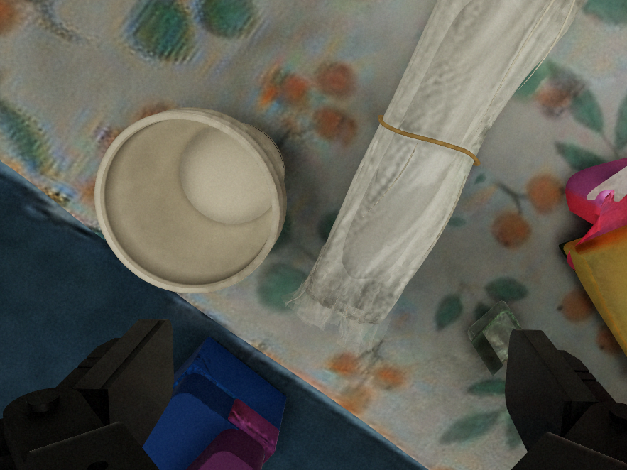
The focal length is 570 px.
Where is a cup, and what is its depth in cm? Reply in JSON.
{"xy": [214, 192], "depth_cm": 31.0}
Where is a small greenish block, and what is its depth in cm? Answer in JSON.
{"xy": [495, 331], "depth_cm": 33.2}
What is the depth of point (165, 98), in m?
0.312
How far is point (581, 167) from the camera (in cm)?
32.8
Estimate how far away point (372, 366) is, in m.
0.352
